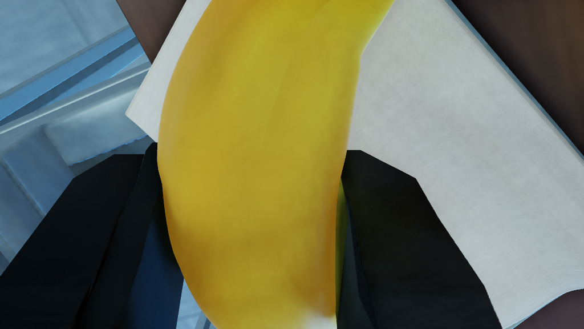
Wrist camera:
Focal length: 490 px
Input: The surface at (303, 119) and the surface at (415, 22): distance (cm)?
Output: The Euclidean distance from the surface at (303, 119) to the surface at (415, 22) measures 4.1 cm.
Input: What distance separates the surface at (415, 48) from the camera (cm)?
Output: The surface at (415, 48) is at a depth of 9.2 cm.
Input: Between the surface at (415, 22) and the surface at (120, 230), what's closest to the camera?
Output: Depth-wise, of the surface at (415, 22) and the surface at (120, 230), the nearer is the surface at (120, 230).
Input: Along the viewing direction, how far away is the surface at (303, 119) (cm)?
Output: In camera coordinates, the surface at (303, 119) has a depth of 6.2 cm.
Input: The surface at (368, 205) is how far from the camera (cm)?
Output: From the lens, the surface at (368, 205) is about 6.9 cm away.
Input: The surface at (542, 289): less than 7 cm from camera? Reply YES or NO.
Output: NO
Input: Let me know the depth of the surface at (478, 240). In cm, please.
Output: The z-distance from the camera to the surface at (478, 240) is 11.7 cm.
